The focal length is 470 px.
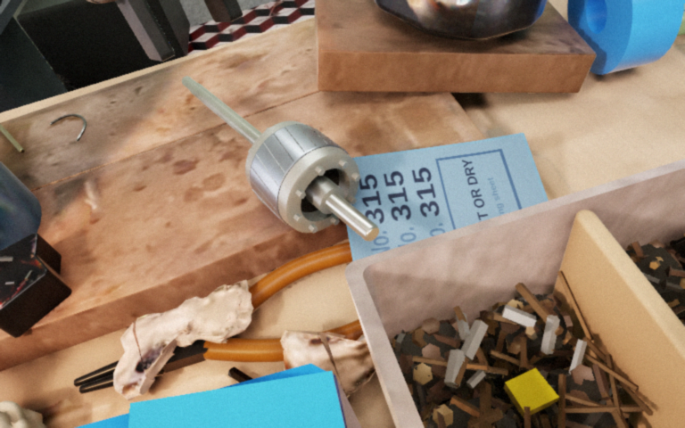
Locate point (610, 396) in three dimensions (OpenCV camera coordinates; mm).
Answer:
(78, 53, 138)

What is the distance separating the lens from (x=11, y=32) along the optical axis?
0.663 m

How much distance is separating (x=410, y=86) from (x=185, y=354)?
190 mm

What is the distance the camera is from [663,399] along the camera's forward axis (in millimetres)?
125

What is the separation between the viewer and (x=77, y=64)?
1.546 metres

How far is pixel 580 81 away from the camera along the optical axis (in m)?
0.288

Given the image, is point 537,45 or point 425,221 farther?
point 537,45

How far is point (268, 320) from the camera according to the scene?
237 millimetres

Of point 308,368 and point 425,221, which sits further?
point 425,221

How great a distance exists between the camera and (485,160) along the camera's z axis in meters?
0.245

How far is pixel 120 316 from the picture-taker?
0.787 feet

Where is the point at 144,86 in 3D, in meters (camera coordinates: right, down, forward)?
(-0.150, -0.097, 0.358)

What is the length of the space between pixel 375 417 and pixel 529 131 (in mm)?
192

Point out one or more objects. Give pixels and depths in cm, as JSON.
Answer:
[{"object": "silver metal rotor", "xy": [276, 173], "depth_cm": 20.8}, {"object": "dark grey block", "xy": [40, 268], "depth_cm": 22.4}, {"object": "crumpled whitish wrapping", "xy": [158, 336], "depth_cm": 22.0}]

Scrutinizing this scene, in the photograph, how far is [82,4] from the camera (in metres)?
1.418

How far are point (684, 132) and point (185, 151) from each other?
0.292 meters

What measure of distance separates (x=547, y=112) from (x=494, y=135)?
3.8 cm

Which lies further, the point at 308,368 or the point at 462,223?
the point at 462,223
